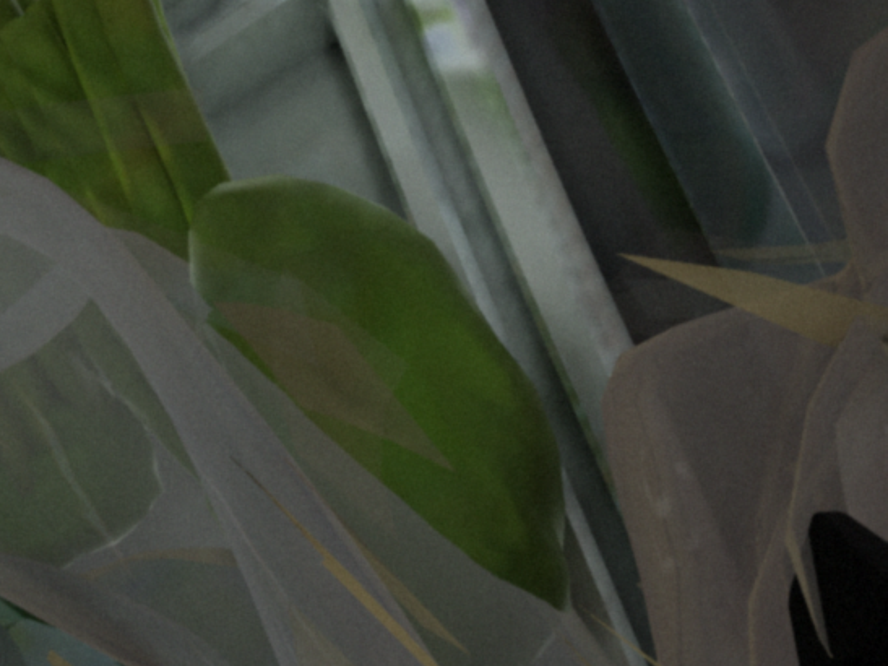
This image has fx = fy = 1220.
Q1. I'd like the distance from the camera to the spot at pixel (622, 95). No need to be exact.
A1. 0.37 m

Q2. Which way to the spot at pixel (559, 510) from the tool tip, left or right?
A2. right

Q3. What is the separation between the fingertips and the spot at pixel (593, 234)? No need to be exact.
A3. 0.26 m

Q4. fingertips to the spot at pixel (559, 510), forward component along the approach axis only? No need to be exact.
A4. 0.13 m

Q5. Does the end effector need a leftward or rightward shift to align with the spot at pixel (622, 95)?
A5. right

